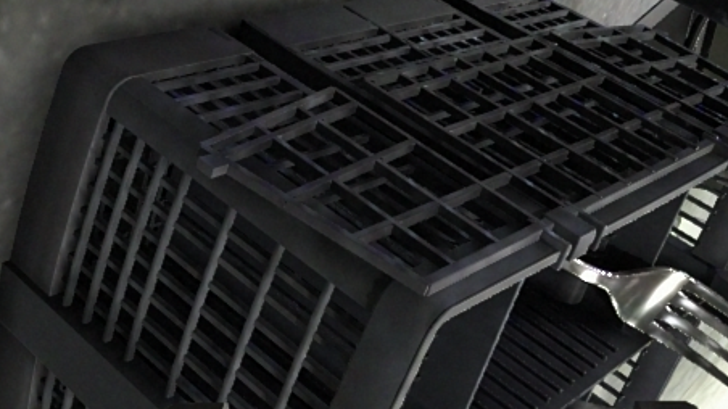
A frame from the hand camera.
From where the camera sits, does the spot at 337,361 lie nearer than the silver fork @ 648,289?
yes
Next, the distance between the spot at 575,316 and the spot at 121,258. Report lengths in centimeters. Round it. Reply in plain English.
Straight line: 15 centimetres.
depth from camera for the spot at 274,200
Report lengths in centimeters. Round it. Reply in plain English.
I'd estimate 26 centimetres.
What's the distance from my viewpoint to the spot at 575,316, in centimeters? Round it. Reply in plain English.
Looks like 40 centimetres.
